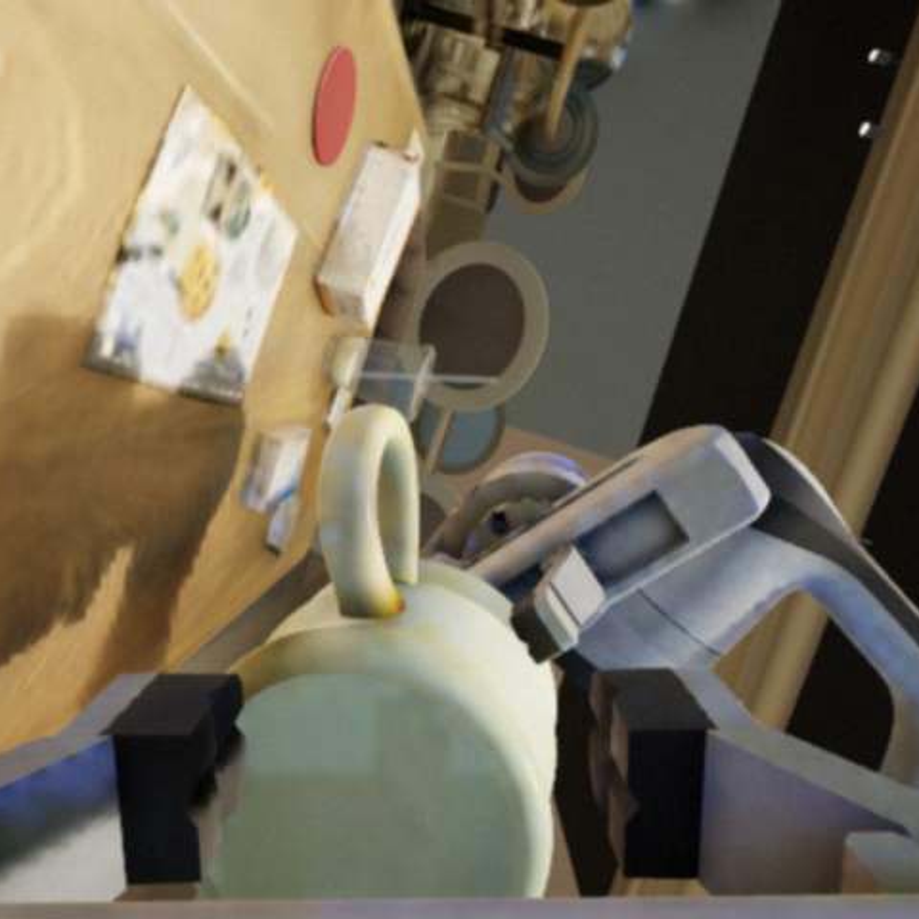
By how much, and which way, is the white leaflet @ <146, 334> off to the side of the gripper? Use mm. 163 mm left
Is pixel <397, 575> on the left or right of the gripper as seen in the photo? left
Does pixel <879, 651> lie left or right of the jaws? right
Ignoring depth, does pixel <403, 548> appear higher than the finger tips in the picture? yes
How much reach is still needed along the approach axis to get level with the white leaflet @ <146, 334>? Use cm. approx. 29.2 cm
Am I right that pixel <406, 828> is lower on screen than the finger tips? yes
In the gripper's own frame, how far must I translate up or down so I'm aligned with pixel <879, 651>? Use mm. 108 mm down
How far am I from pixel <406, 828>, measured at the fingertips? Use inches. approx. 3.5 in
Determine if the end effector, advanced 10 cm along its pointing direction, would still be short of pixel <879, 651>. yes
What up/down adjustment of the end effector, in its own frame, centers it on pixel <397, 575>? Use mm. 18 mm down
